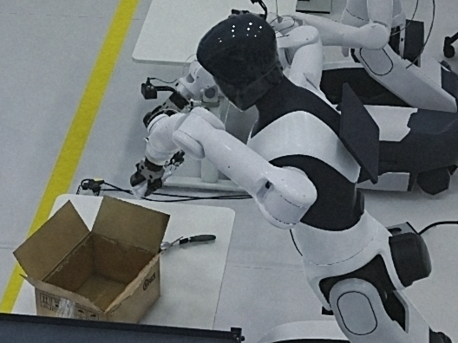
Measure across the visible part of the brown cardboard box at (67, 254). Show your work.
Real size ≈ 41.0 cm
Edge pixels: (14, 250), (159, 262)
Size in pixels = √((159 − 14)² + (262 − 250)²) = 145 px
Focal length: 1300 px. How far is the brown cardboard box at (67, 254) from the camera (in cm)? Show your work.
Distance from the camera = focal length × real size ÷ size in pixels = 1300 × 41.0 ÷ 145 = 367.6 cm
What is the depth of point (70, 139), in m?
5.763
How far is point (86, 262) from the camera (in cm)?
387.6
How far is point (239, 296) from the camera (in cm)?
483.0
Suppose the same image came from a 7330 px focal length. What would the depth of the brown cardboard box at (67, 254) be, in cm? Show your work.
Distance from the camera = focal length × real size ÷ size in pixels = 7330 × 41.0 ÷ 145 = 2072.6 cm
